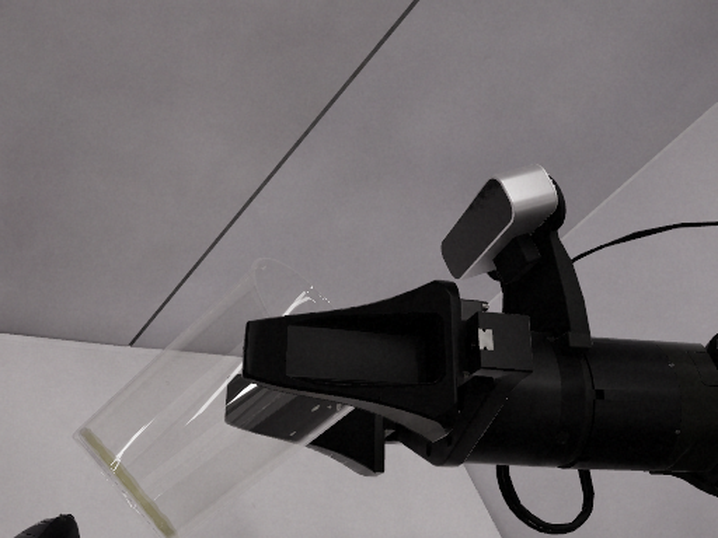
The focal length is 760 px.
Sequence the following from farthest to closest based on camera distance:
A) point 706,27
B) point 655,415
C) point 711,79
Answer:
1. point 711,79
2. point 706,27
3. point 655,415

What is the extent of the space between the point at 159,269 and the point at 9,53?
224mm

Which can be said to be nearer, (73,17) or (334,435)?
(334,435)

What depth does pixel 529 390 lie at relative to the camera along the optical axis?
294 millimetres

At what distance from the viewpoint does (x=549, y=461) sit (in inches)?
12.10

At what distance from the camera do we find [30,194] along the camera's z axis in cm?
50.0

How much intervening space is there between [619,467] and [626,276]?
1.698 ft

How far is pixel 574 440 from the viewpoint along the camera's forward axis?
0.300 meters

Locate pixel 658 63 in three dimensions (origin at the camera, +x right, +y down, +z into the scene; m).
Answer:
(0.265, -0.182, 0.670)

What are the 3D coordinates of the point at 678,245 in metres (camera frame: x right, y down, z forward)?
(0.324, -0.023, 0.767)

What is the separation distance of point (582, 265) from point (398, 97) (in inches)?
14.37

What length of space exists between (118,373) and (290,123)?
0.266m

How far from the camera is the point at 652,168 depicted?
79.7 centimetres

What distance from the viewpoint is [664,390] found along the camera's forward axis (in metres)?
0.307

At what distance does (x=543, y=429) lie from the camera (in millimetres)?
295

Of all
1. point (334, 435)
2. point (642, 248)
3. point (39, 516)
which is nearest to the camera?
point (334, 435)

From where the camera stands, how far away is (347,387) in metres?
0.256

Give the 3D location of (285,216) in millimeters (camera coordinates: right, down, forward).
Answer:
(-60, -43, 620)

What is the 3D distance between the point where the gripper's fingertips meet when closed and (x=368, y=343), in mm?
154

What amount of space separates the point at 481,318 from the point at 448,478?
25.14 inches

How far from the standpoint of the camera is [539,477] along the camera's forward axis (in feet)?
2.718

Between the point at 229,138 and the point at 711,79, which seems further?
the point at 711,79

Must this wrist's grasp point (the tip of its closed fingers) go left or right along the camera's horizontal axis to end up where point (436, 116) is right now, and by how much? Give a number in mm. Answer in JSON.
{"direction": "right", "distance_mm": 56}

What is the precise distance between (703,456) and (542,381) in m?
0.086

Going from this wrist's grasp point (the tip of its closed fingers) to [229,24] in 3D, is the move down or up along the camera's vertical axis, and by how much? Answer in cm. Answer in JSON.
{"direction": "up", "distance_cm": 19.5}

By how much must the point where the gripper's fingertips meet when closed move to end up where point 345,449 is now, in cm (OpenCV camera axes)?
(-1.2, 3.4, 21.7)

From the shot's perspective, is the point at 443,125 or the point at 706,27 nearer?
the point at 443,125
